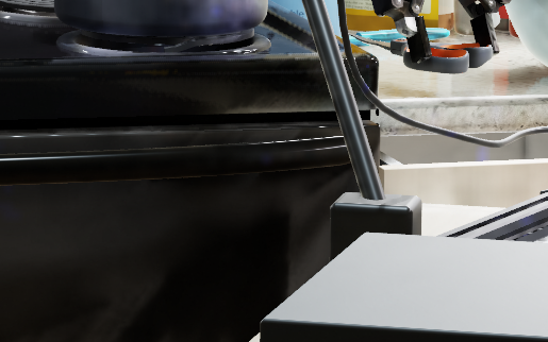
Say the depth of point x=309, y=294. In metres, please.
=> The depth is 2.04 m.
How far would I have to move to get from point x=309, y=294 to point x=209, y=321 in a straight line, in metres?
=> Around 0.97 m.
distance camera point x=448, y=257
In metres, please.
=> I'd say 2.16 m.
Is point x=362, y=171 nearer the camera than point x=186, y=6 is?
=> yep
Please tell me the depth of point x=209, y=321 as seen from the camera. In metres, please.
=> Roughly 3.00 m.
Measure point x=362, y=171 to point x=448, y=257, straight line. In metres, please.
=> ~0.42 m
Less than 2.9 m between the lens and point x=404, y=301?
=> yep
